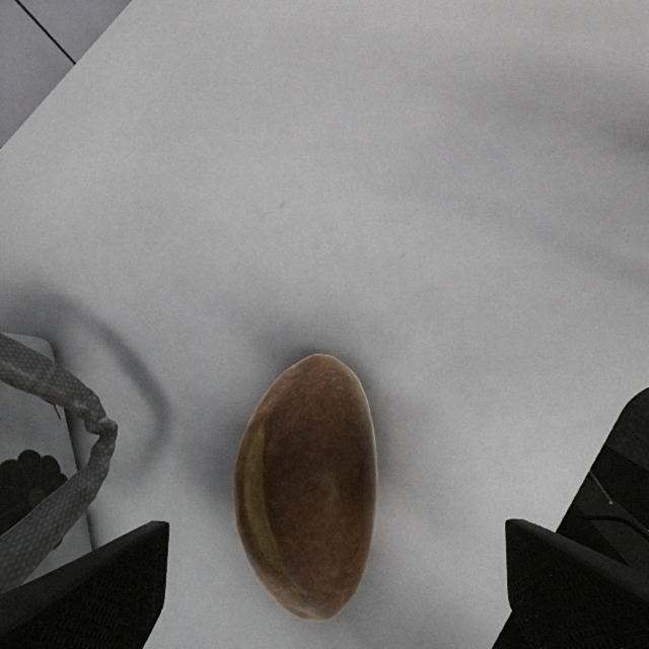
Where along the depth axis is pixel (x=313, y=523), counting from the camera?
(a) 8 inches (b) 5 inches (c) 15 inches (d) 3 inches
b
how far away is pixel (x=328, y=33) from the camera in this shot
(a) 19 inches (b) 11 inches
b
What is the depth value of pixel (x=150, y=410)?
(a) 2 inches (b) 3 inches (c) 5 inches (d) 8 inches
d
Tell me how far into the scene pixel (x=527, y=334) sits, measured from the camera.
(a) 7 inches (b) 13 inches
a
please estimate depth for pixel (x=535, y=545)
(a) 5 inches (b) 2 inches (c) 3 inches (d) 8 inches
c
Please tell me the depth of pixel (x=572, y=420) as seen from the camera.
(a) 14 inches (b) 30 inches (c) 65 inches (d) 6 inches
d
